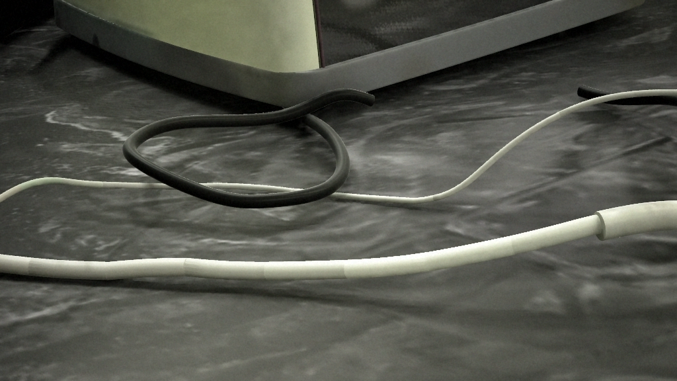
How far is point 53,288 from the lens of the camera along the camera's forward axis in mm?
798

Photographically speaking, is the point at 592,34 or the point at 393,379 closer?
the point at 393,379

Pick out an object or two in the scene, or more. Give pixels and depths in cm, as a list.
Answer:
- thick white cable (635,220): 73.9 cm
- black cord (193,188): 85.0 cm

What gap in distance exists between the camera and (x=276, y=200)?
84.5 cm

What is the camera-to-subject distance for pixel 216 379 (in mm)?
710

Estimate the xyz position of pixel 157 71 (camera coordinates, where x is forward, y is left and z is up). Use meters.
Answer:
(1.078, 0.106, 0.070)

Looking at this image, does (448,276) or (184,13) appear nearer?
(448,276)

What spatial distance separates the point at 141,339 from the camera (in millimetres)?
746

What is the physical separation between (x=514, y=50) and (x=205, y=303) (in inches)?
14.41

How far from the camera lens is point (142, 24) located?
1042 mm

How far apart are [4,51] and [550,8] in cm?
33.4

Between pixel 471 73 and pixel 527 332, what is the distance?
1.094 feet

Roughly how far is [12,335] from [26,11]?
46.2cm

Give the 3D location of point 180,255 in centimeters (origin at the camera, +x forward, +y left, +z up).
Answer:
(82.4, 7.0, -2.9)

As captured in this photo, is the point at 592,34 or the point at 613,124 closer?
the point at 613,124

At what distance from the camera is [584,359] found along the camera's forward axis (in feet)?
2.329

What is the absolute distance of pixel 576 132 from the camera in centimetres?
94.5

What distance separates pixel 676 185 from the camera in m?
0.871
